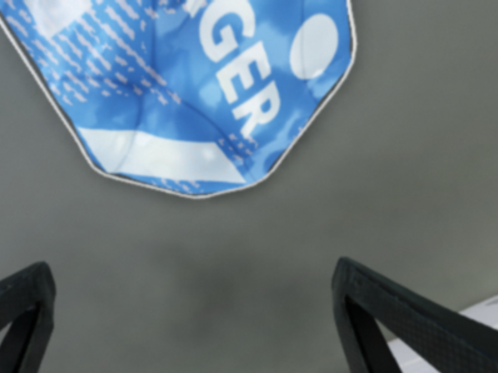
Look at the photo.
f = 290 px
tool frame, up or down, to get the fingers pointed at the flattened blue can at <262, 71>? Up
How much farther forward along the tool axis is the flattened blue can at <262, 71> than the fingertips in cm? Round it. 4 cm
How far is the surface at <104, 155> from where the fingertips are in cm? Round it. 6 cm
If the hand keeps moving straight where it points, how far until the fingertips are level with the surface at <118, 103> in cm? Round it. 4 cm
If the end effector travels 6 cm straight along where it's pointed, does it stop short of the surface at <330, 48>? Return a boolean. False
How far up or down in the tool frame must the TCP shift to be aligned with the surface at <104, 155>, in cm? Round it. Up 3 cm
